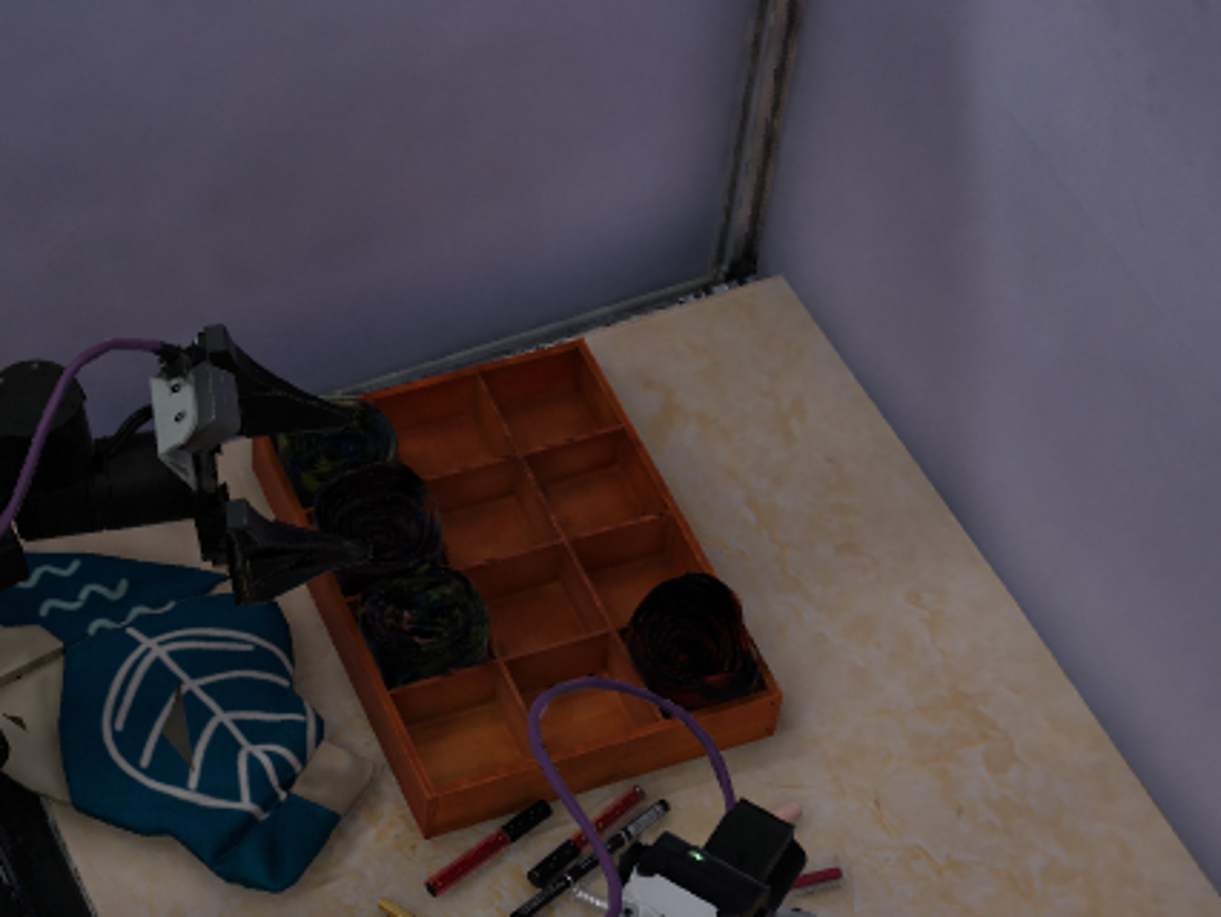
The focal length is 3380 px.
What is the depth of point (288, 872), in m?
2.237
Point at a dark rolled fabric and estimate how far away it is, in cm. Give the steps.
Position in the image: (674, 637)
Edges: (668, 579), (709, 707)
Apparent size = sqrt((709 - 668)**2 + (707 - 579)**2) = 134 px
Real size ~ 9.7 cm
Depth = focal length * real size / apparent size = 3380 * 9.7 / 134 = 244.7 cm
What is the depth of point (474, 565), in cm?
237.1
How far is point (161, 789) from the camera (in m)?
2.255
